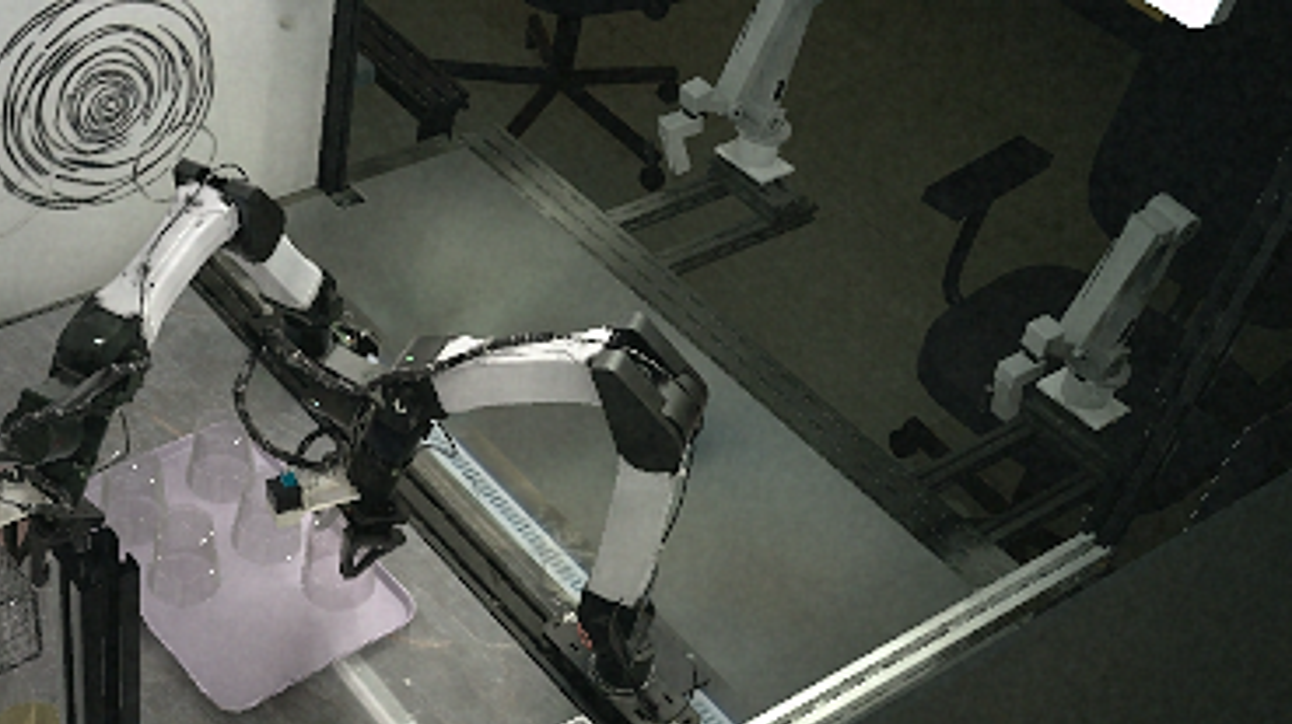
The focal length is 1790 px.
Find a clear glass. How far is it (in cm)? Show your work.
Location: (173, 554)
Endpoints: (183, 503), (183, 607)
Size in the image = 607 - 503 = 104 px
Real size ≈ 11.6 cm
Distance = focal length × real size / size in the image = 1790 × 11.6 / 104 = 199.7 cm
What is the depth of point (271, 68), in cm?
235.2
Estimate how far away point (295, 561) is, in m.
2.044
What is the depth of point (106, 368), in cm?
170.1
